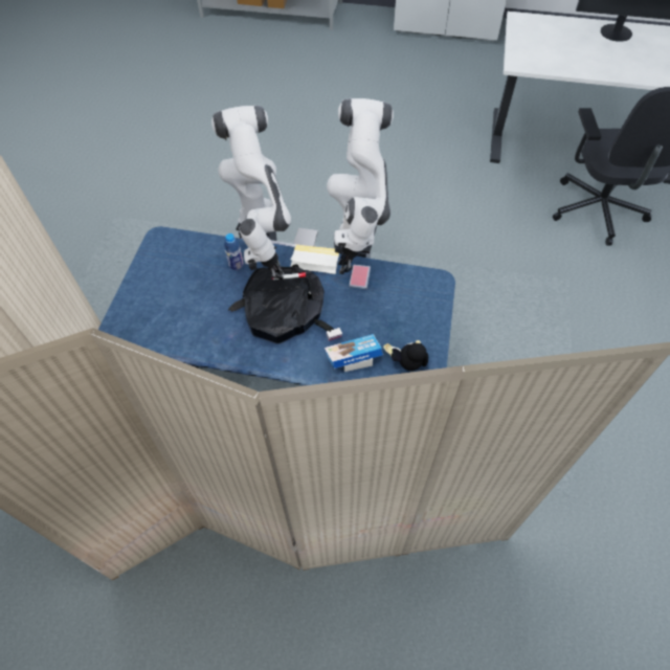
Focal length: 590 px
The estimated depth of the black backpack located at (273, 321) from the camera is 2.50 m.
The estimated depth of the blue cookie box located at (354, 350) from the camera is 2.40 m.
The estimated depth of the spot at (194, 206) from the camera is 4.03 m.
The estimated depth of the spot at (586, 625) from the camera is 2.59 m.
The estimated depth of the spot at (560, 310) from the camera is 3.53 m.
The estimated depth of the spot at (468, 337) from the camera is 3.42 m.
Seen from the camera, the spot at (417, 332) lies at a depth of 2.56 m.
